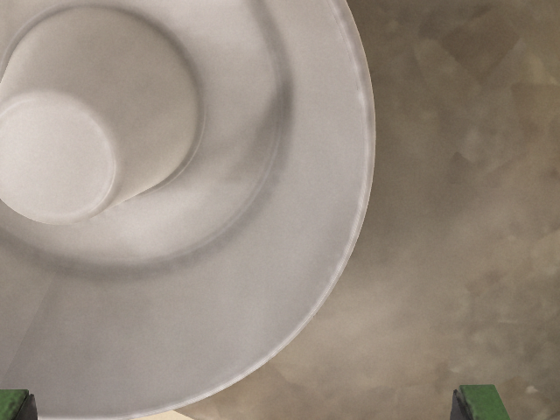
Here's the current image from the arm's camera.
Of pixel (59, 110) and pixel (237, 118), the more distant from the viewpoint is pixel (237, 118).
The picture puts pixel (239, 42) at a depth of 24.5 cm.
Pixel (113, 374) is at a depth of 23.7 cm.
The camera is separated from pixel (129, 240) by 27.5 cm.
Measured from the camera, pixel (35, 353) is 24.1 cm away.
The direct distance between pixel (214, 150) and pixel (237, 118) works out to 1.6 cm.
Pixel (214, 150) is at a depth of 26.1 cm.
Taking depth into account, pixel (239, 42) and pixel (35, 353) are 13.7 cm apart.
